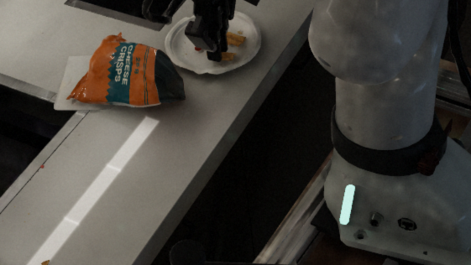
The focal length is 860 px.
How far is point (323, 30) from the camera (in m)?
0.777
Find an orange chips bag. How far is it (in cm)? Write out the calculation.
Location: (131, 85)
Endpoints: (125, 105), (130, 42)
Size in the image = √((130 − 125)² + (105 − 42)²) = 63 px
Actual size ≈ 9.0 cm
Depth = focal length × actual size / size in the image = 860 × 9.0 / 63 = 122.9 cm
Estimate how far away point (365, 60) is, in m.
0.768
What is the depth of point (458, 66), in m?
0.837
